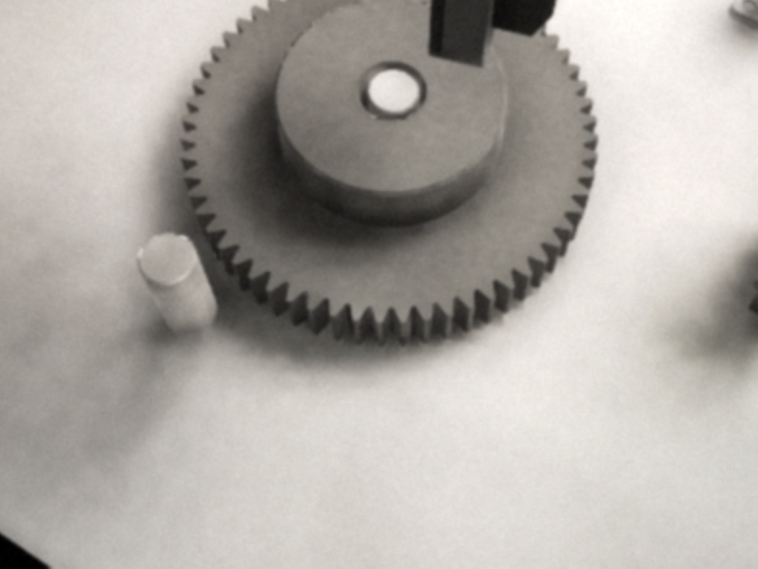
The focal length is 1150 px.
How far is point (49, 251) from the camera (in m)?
0.171
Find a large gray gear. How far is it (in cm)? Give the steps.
Location: (487, 209)
Endpoints: (200, 68), (568, 246)
Span in pixels = √((568 − 200)² + (246 − 68)²) = 409 px
Physical span ≈ 6.3 cm
Distance from the camera = focal length × physical span ÷ span in pixels = 1150 × 6.3 ÷ 409 = 17.7 cm
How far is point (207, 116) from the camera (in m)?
0.173
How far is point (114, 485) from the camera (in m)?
0.156
